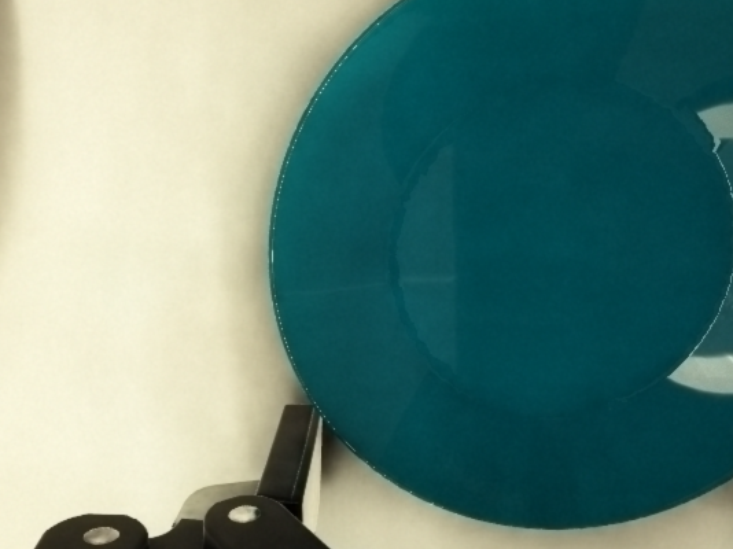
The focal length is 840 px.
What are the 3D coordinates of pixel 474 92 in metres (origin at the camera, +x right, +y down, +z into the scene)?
(0.017, -0.029, 0.139)

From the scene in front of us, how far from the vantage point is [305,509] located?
12.6 centimetres

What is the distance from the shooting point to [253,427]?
6.33 inches

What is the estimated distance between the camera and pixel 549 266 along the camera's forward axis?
0.481 ft

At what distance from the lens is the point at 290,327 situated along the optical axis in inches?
5.66

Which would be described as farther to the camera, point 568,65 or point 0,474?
point 0,474

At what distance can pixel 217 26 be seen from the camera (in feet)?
0.468

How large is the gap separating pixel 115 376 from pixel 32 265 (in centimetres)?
2.6

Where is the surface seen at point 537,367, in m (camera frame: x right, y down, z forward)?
(0.031, 0.017, 0.151)

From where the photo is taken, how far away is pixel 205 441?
0.532 feet

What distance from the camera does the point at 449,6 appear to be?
13.1 centimetres

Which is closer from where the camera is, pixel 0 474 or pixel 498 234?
pixel 498 234

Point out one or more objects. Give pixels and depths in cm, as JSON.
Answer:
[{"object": "small teal plate", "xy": [674, 212], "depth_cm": 14.3}]

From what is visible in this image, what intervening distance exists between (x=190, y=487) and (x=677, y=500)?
9.3 cm

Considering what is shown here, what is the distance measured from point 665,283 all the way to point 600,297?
0.036 ft

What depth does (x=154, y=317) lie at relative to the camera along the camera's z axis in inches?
6.15
